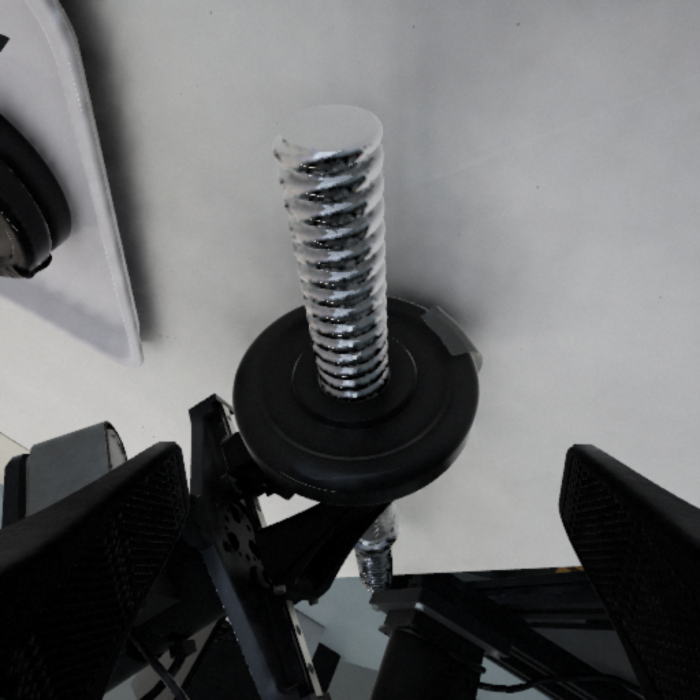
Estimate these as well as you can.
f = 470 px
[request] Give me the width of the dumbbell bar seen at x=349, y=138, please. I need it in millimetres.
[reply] 25 mm
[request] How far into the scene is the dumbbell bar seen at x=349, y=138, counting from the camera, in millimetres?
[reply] 106 mm
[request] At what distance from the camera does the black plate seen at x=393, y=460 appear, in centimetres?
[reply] 15.5 cm
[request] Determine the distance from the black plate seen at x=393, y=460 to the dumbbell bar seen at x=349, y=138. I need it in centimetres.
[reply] 9.8 cm
